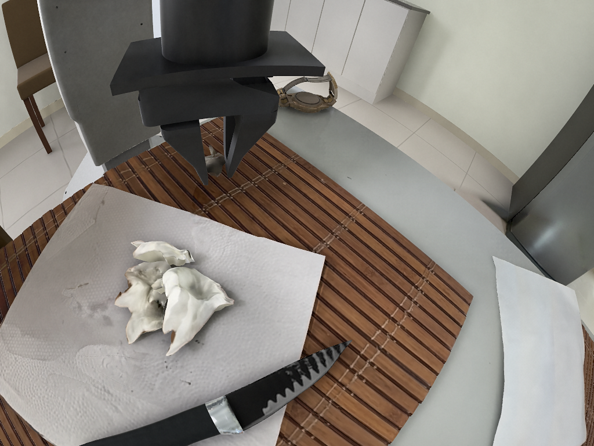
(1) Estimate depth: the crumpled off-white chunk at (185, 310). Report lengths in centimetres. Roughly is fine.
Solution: 14
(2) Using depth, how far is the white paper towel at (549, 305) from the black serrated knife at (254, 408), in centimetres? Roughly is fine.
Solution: 33
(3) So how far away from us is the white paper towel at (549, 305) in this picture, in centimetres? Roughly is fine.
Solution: 21
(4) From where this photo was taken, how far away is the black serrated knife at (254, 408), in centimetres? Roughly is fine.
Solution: 13
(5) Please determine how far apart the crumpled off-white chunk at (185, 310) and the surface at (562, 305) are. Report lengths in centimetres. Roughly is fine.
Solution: 40
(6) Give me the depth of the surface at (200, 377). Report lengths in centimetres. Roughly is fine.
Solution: 13
